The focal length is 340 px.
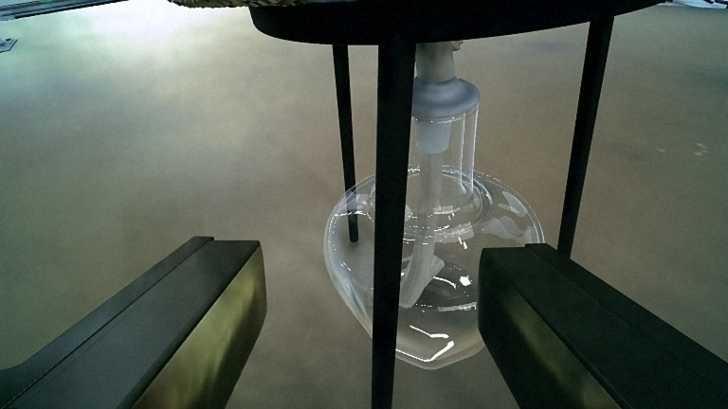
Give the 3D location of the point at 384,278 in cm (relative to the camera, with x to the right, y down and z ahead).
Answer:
(0.4, 1.4, 6.3)

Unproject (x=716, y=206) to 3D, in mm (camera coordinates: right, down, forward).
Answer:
(196, 1, 191)

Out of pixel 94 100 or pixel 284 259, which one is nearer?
pixel 284 259

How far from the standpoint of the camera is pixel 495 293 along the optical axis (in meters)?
0.06

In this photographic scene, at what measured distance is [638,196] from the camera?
8.03 inches

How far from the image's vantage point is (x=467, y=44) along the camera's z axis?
487 mm

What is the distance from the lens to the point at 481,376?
132 millimetres

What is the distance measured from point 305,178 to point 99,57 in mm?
639

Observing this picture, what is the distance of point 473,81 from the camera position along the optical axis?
14.63 inches

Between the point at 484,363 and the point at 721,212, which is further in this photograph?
the point at 721,212

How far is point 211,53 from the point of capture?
57.9cm

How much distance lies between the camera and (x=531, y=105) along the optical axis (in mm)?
313

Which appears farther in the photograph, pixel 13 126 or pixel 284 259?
pixel 13 126

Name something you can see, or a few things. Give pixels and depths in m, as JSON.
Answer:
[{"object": "black tripod", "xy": [379, 19], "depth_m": 0.044}]

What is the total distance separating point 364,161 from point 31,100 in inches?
19.60

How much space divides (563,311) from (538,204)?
0.17 meters

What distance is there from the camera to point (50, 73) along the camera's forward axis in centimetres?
57.0

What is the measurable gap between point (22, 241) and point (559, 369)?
0.30m
